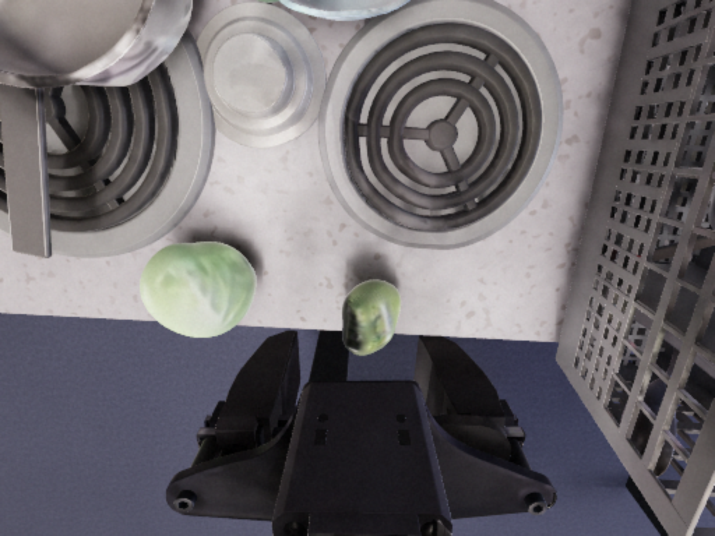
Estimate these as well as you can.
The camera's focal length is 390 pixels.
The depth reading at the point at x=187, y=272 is eighteen centimetres.
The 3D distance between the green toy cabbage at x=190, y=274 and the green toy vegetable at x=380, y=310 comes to nine centimetres.
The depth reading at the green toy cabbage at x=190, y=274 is eighteen centimetres.
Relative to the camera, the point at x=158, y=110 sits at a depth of nineteen centimetres.
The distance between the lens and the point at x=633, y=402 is sixteen centimetres.
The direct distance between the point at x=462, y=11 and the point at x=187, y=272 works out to seventeen centimetres.
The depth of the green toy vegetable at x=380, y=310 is twenty centimetres.
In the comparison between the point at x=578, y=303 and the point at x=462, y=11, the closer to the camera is the point at x=462, y=11.
